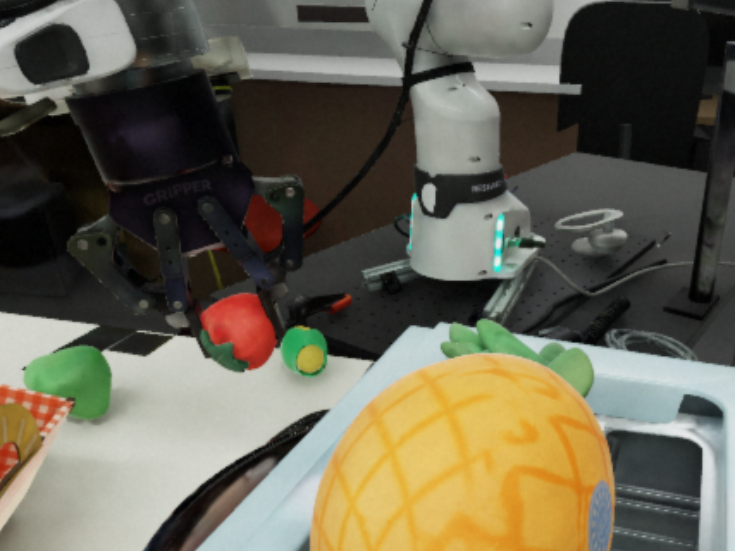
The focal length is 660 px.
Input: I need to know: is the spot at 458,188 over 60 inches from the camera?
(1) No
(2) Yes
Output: 1
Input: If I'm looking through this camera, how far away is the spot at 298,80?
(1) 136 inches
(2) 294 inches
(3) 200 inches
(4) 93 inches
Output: 4
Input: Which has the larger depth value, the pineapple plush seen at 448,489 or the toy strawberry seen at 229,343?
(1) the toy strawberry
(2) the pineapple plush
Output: 1
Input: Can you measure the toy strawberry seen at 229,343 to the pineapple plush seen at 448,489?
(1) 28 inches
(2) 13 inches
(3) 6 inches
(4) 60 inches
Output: 2
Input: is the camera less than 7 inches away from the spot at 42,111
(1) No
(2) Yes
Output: 1
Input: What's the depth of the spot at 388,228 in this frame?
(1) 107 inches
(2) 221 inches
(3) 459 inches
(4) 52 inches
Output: 4
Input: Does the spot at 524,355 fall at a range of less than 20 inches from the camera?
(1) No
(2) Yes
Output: 2
